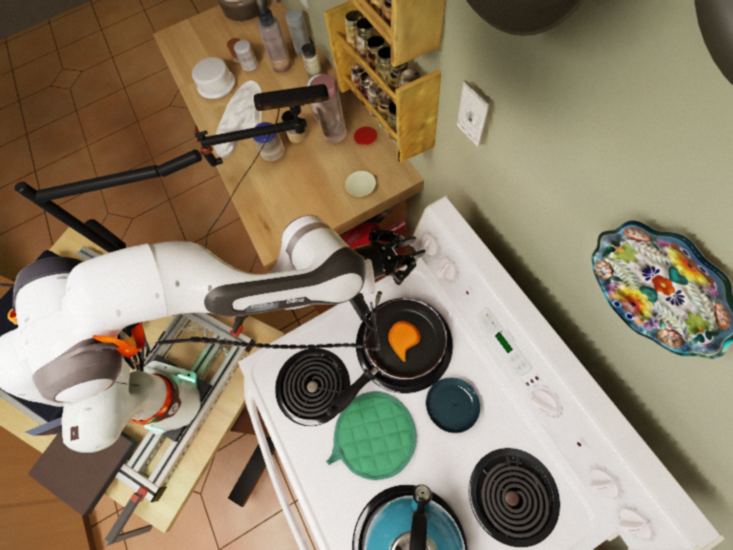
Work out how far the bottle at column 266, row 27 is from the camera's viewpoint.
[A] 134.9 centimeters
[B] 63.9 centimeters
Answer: A
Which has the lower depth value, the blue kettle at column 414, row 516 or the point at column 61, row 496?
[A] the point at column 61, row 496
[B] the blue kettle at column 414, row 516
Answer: B
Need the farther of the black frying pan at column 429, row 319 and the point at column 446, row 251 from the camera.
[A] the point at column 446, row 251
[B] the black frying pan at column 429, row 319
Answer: B
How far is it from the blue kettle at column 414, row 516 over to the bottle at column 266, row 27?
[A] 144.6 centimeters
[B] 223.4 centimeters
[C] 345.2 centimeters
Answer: A
